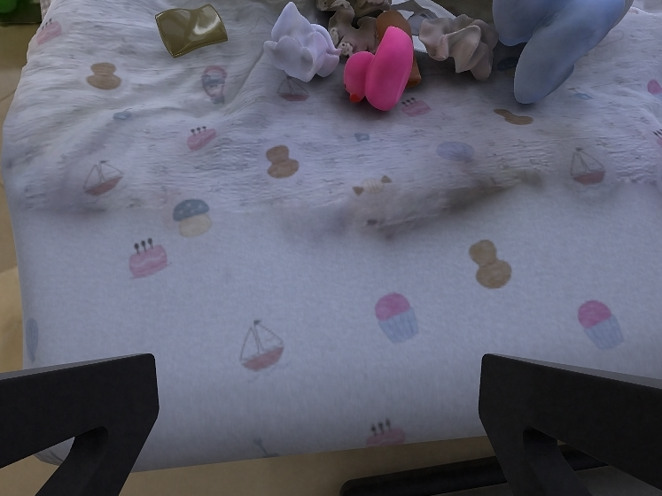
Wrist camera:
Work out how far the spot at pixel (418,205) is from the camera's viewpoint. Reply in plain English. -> In this image, the depth of the spot at pixel (418,205) is roughly 178mm.
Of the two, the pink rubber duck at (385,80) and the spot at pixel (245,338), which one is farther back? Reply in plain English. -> Looking at the pink rubber duck at (385,80) and the spot at pixel (245,338), the one further back is the pink rubber duck at (385,80).
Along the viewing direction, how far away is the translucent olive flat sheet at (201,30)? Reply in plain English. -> The depth of the translucent olive flat sheet at (201,30) is 236mm.
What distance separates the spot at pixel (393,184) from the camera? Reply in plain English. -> The estimated depth of the spot at pixel (393,184) from the camera is 186mm.
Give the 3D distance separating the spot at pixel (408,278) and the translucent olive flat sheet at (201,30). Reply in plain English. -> The distance of the spot at pixel (408,278) from the translucent olive flat sheet at (201,30) is about 242mm.
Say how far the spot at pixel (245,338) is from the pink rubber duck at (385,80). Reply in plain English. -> The spot at pixel (245,338) and the pink rubber duck at (385,80) sit about 183mm from each other.
